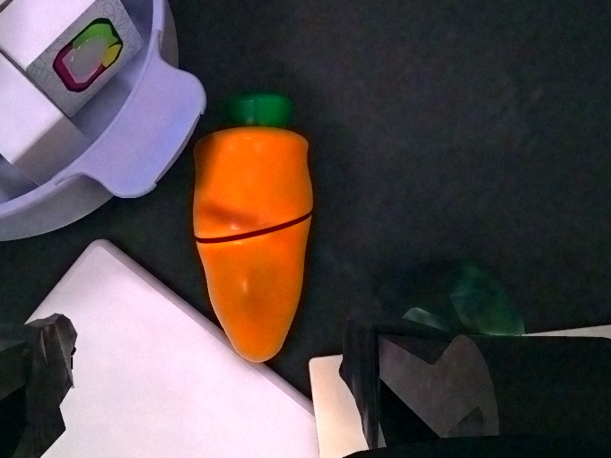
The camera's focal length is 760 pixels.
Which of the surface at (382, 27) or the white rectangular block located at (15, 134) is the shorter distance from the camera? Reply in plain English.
In the depth comparison of the surface at (382, 27) and the white rectangular block located at (15, 134), the closer one is the white rectangular block located at (15, 134).
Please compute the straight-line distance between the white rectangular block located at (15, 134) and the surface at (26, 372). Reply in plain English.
The actual distance between the white rectangular block located at (15, 134) and the surface at (26, 372) is close to 103 mm.
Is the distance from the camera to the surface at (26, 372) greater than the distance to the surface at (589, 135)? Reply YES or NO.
NO.
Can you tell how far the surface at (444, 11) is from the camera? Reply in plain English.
The z-distance from the camera to the surface at (444, 11) is 264 mm.
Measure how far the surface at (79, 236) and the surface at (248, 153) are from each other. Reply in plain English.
Taking depth into account, the surface at (79, 236) and the surface at (248, 153) are 75 mm apart.
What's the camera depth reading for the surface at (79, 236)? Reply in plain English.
The distance from the camera to the surface at (79, 236) comes out to 252 mm.
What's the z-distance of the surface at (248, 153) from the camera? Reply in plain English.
As far as I can tell, the surface at (248, 153) is 215 mm from the camera.
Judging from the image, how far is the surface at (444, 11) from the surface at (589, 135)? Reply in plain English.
Between the surface at (444, 11) and the surface at (589, 135), the distance is 64 mm.
